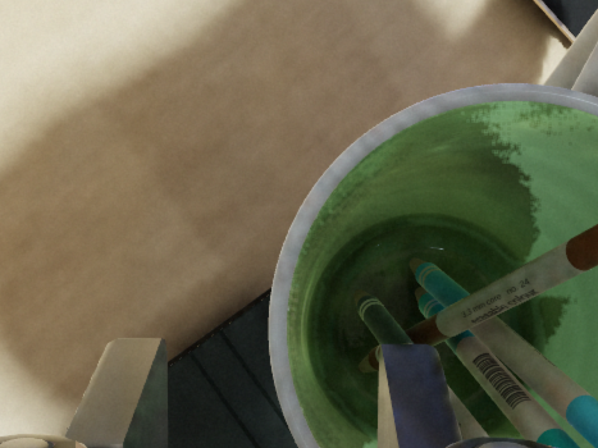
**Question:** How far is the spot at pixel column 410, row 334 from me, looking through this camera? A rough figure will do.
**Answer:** ~28 centimetres

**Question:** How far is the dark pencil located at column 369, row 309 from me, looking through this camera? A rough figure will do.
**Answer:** ~29 centimetres

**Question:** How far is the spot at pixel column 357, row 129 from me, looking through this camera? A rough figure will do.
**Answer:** ~35 centimetres

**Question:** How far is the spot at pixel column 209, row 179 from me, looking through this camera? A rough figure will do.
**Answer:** ~35 centimetres

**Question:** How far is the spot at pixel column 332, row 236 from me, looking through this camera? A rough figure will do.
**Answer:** ~28 centimetres

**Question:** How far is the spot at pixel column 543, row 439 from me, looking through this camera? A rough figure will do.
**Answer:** ~20 centimetres

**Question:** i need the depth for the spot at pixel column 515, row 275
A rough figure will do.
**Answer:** ~23 centimetres

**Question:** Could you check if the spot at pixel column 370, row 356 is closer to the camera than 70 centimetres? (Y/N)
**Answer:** Y

